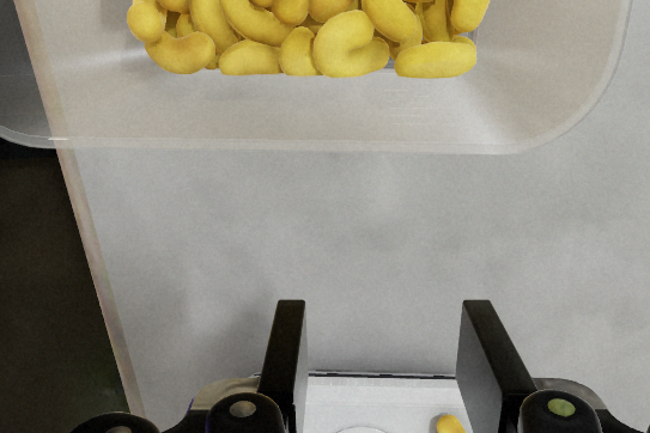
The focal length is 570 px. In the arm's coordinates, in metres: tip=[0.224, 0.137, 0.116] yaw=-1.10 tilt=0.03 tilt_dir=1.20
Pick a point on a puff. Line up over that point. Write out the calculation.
Puff: at (237, 61)
Going straight down, the gripper lands at: (370, 174)
Offset right in the picture ≈ -0.056 m
Offset up in the picture ≈ 0.055 m
Picture right, in the arm's axes = (cos(yaw), sin(yaw)) = (cos(-1.10), sin(-1.10)) = (0.454, -0.891)
Picture up, in the arm's axes = (-sin(yaw), cos(yaw)) = (0.891, 0.454)
Move = offset right × picture right + offset up × picture up = -0.056 × (0.454, -0.891) + 0.055 × (0.891, 0.454) = (0.024, 0.075) m
New position = tip + move = (0.224, 0.137) + (0.024, 0.075) = (0.248, 0.212) m
Distance to move = √(0.024² + 0.075²) = 0.079 m
Lined up before the move (within 0.02 m)? 0.079 ≥ 0.02, so no
